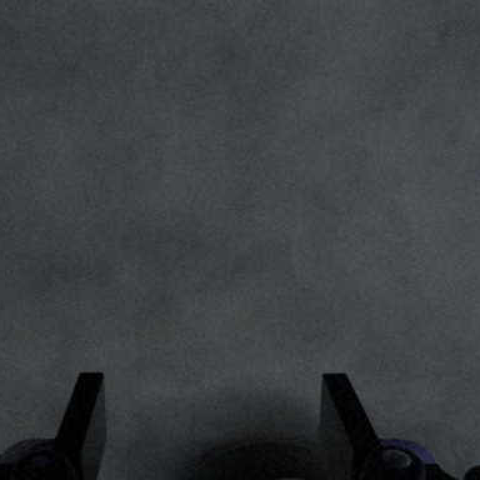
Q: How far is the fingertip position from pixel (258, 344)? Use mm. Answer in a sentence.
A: Pixel (258, 344) lies roughly 263 millimeters from the fingertips.
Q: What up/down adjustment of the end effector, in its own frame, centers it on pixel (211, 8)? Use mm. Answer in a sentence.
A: For the arm to point straight at pixel (211, 8), its up/down shift in the gripper's frame is 130 millimeters up.
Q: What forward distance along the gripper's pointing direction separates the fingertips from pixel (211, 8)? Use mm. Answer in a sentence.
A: Only counting the approach direction, pixel (211, 8) is forward of the fingertip plane by 286 millimeters.
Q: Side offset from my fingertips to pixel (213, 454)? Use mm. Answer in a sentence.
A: To line the gripper up with pixel (213, 454), it needs to move 8 millimeters right.
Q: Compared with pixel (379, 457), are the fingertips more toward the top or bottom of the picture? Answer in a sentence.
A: The fingertips are nearer the top of the picture than pixel (379, 457).
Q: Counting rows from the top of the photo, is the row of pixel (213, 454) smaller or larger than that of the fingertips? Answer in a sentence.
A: The row number is larger for pixel (213, 454).
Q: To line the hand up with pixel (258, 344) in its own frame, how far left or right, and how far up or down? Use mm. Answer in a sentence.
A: In gripper coordinates, pointing the fingers straight at pixel (258, 344) calls for a shift of 40 millimeters right and 100 millimeters down.
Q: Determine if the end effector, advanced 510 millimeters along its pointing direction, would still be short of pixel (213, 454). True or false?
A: False
